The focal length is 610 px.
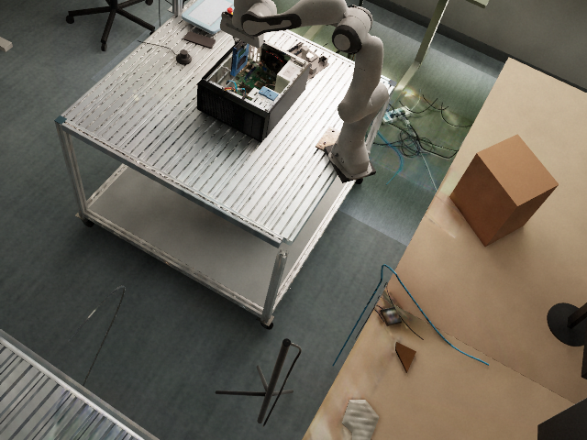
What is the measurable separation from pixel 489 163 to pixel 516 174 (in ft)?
0.408

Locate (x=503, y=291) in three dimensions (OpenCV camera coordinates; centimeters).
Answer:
(91.7, 31.1, 266.3)

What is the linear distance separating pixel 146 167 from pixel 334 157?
2.763 feet

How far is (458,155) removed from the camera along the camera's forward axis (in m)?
3.068

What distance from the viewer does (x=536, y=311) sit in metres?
2.631

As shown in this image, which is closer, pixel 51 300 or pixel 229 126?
pixel 229 126

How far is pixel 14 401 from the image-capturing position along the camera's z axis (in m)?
2.053

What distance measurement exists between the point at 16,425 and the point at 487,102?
2711 mm

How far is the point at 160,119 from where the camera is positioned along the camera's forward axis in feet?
9.218

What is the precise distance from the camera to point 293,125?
291.4cm

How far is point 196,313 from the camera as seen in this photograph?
10.636 ft

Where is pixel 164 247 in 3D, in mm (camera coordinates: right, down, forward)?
(-690, 150, 3258)

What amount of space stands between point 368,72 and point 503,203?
810mm

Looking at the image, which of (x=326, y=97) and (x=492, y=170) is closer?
(x=492, y=170)

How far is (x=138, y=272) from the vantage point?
332.0 cm

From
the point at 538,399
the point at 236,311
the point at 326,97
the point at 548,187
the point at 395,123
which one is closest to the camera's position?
the point at 538,399

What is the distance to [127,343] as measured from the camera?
3.097 metres
